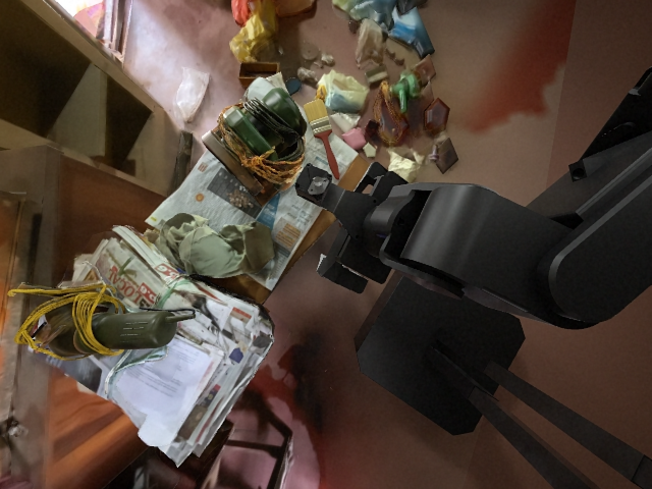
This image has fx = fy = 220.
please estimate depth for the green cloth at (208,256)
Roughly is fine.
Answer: About 0.51 meters.
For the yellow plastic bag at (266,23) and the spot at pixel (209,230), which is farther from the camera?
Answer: The yellow plastic bag at (266,23).
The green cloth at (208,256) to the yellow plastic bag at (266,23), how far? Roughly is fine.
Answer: About 1.74 meters.
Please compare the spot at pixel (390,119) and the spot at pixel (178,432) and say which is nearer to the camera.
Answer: The spot at pixel (178,432).
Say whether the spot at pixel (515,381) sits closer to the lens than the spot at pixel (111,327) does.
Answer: No.
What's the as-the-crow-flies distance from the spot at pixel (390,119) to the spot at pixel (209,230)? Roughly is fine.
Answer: About 1.28 meters.
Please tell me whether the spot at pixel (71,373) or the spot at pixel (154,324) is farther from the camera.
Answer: The spot at pixel (71,373).
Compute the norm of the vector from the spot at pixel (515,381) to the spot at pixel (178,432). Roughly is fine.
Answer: About 0.83 meters.
